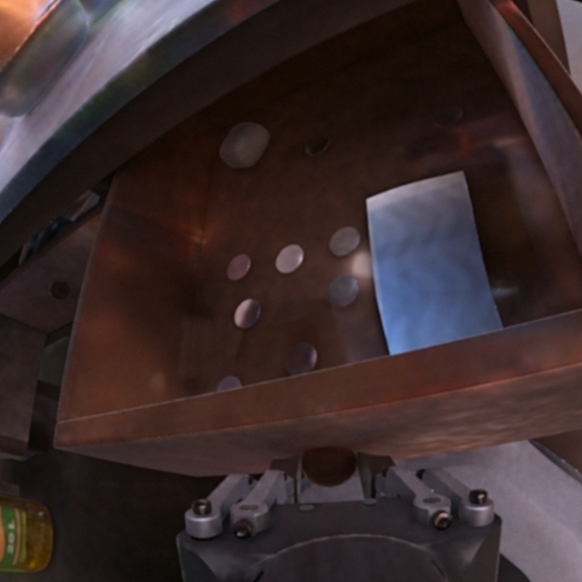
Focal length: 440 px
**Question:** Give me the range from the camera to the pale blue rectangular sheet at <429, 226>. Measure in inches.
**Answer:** 11.0 in

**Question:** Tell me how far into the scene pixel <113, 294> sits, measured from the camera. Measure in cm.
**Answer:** 32.1 cm

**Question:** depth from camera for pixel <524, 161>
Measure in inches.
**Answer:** 10.7 in

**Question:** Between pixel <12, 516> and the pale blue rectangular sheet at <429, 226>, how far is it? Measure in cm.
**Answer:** 152.9 cm

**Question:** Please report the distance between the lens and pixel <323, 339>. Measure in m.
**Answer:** 0.302 m

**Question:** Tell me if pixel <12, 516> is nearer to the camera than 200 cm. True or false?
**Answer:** true

